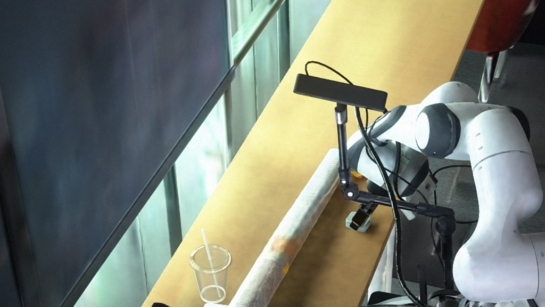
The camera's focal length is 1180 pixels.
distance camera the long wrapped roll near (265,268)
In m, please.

Depth: 2.62 meters.

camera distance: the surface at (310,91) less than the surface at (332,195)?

yes

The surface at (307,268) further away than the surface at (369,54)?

no

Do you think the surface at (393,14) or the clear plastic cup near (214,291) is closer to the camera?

The clear plastic cup near (214,291) sits closer.

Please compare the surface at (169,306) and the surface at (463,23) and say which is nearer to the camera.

It looks like the surface at (169,306) is nearer.

